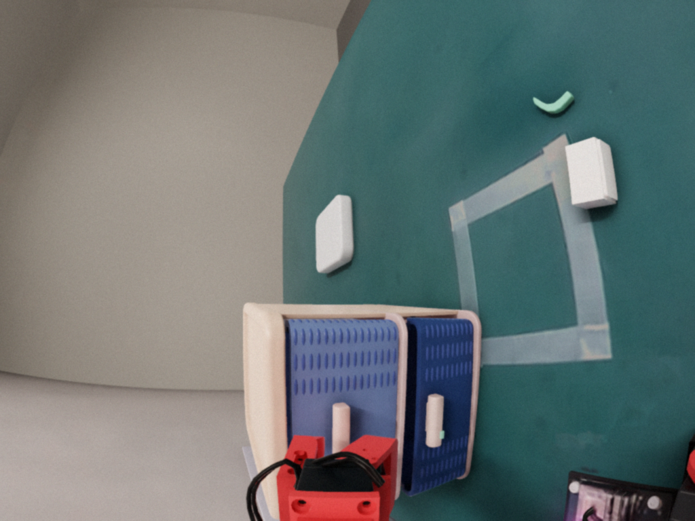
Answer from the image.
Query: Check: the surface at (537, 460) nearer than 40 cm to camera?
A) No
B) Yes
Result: B
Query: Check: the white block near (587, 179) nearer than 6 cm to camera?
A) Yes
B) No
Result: B
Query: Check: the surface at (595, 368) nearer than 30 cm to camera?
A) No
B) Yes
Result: B
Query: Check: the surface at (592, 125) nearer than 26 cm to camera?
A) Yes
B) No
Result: A
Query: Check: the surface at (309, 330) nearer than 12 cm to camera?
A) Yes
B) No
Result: B
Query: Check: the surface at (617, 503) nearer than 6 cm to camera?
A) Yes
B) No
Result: B
